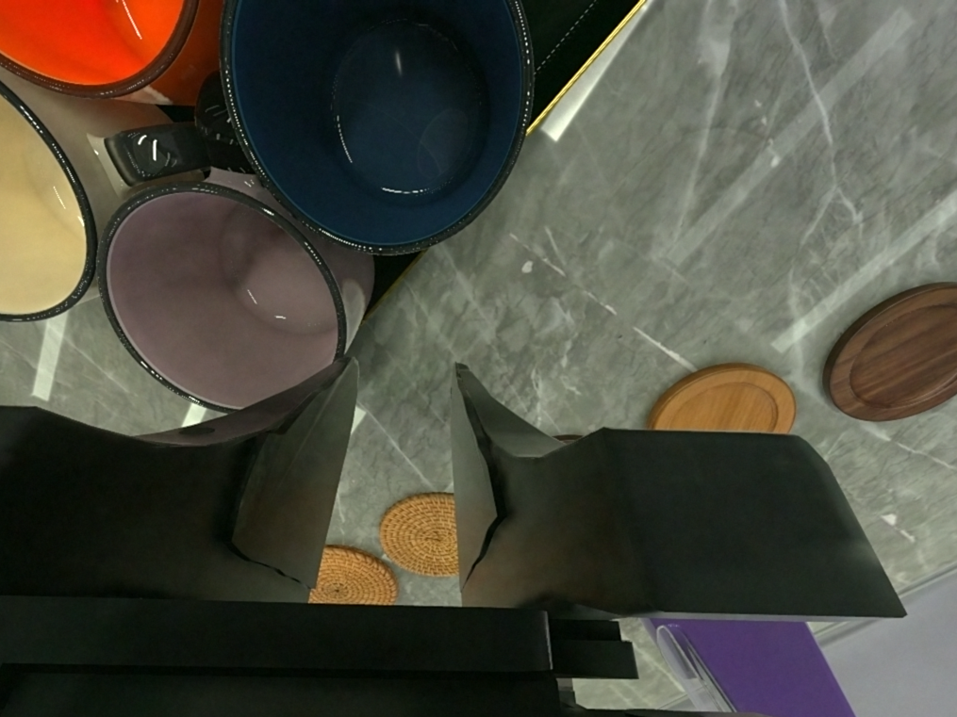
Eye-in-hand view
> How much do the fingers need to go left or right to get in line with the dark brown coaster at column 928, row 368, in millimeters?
It comes to 306 mm to the right.
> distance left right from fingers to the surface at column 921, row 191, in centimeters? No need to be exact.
25 cm to the right, more or less.
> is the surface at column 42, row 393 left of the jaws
yes
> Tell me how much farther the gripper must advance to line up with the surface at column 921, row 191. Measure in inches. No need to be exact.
5 in in the pointing direction.
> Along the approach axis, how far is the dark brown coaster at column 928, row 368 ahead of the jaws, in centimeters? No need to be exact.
I'd say 7 cm.
